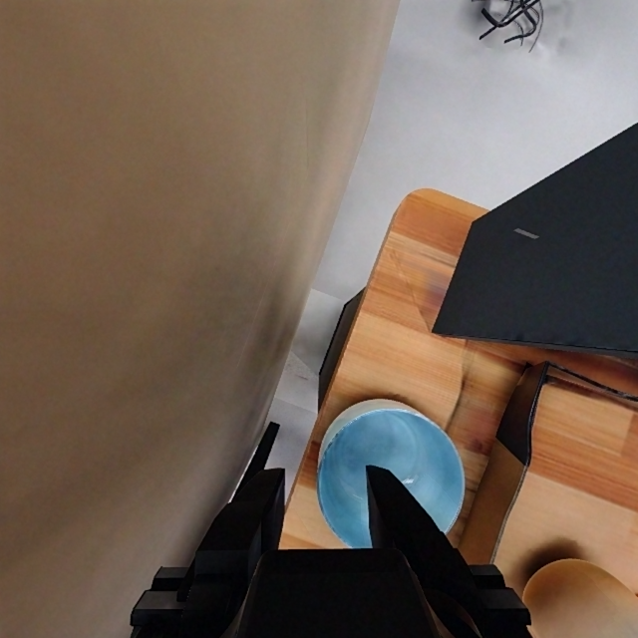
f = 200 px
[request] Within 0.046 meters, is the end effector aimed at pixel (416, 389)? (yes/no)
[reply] no
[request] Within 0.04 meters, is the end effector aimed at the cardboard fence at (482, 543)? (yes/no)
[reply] no
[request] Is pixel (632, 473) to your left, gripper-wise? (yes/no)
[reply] no
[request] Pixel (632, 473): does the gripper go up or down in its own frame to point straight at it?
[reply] down
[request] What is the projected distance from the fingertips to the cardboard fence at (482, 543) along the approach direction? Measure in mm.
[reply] around 15 millimeters
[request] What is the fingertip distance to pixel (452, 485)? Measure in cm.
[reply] around 7 centimeters
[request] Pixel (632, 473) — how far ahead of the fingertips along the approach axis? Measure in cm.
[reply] around 3 centimeters
